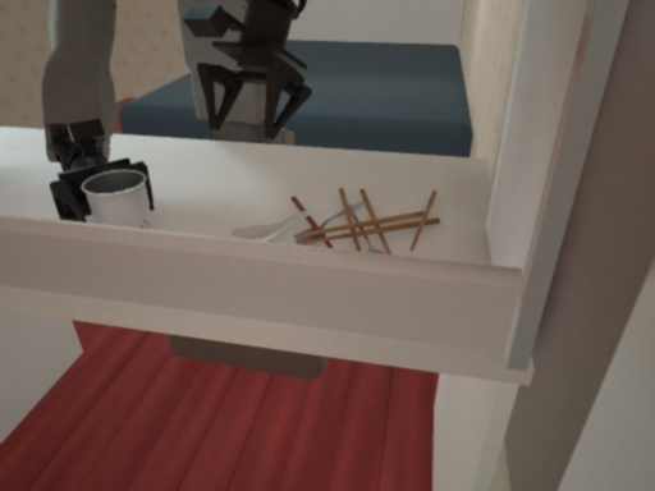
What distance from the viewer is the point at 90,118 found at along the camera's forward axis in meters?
0.79

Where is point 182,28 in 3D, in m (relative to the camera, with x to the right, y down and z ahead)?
(-0.321, -0.479, 1.061)

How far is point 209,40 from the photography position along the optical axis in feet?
3.48

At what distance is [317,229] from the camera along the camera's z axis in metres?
0.71

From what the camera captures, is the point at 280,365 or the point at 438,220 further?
the point at 280,365

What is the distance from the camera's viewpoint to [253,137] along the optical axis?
1.18 m

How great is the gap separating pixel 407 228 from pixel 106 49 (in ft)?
1.97

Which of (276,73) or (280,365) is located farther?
(280,365)

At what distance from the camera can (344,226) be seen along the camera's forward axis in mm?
710

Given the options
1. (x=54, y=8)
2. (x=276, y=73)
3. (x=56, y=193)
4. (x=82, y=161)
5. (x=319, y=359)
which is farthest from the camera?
(x=319, y=359)

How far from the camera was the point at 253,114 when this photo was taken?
112.4 cm

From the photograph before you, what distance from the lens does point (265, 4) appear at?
1.856ft

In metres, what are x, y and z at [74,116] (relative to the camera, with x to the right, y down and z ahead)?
(-0.414, -0.211, 0.787)

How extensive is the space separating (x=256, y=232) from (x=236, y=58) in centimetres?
24.7

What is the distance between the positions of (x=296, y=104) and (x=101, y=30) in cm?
45.8

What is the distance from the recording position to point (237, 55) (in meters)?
0.61

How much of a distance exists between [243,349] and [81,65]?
86.0 centimetres
